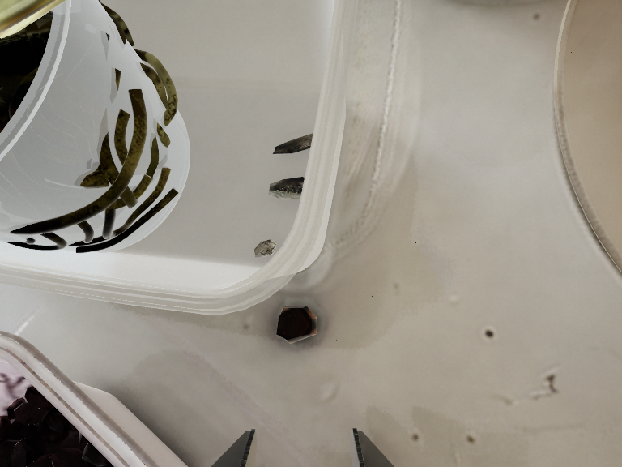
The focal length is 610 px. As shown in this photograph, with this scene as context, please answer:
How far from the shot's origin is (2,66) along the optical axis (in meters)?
0.196

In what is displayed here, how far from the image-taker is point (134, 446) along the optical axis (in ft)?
0.588

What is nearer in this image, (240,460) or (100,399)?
(240,460)

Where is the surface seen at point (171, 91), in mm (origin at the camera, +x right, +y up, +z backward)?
(-56, 56, -241)

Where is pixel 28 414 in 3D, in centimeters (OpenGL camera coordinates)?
(-10.6, -6.8, -22.7)

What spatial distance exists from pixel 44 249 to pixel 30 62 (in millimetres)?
67

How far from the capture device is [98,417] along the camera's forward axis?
184 millimetres

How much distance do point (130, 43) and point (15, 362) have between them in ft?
0.419

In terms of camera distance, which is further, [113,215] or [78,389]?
[113,215]

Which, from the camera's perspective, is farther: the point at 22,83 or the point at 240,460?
the point at 22,83

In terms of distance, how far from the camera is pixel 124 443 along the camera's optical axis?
0.587 ft

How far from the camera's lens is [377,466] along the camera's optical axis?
0.126 metres

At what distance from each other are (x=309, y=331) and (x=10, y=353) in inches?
4.13

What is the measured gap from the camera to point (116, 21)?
0.715 feet

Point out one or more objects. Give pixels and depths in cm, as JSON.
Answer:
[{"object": "potted orchid", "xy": [139, 139], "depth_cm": 20.2}, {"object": "dark brown chunk", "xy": [295, 319], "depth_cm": 23.8}]

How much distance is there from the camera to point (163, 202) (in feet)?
0.779

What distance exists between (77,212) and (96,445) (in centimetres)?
7.5

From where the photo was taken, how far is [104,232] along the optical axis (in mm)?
222
